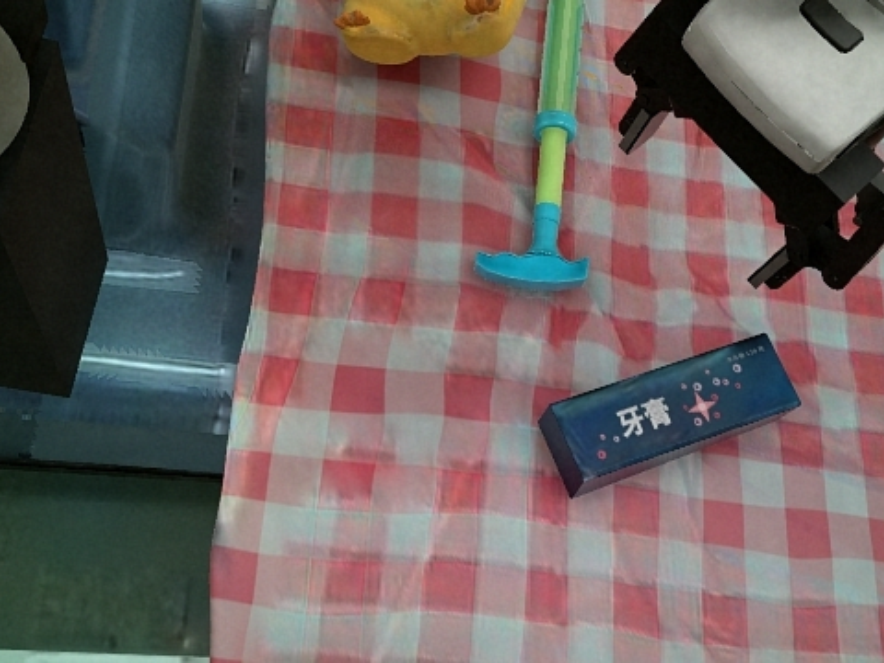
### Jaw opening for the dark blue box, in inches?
2.4

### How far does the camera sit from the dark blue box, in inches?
25.7

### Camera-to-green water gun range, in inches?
29.4

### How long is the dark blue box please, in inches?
6.5

